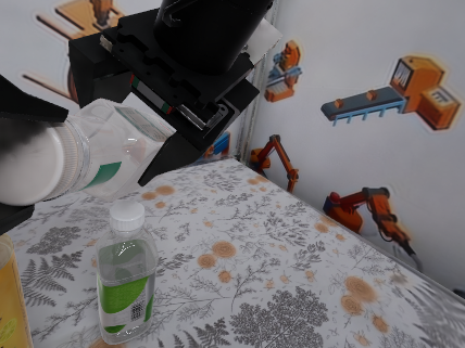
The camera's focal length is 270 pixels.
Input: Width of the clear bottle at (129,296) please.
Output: 2.3 in.
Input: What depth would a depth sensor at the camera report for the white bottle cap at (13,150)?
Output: 4.2 in.
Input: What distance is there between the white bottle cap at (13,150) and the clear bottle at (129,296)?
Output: 8.9 in.
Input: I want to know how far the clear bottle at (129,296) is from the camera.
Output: 10.8 in.
